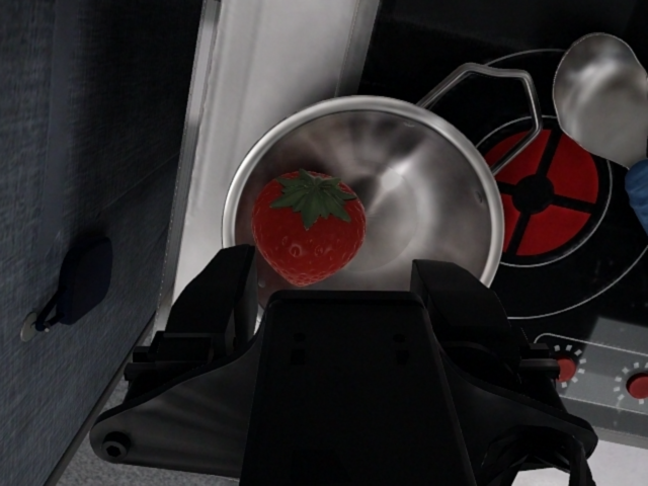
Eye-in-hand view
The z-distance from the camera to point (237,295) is 139 millimeters.
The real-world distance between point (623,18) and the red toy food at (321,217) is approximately 128 millimeters.
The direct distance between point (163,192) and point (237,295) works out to 417 millimeters.
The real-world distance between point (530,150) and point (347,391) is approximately 164 millimeters.
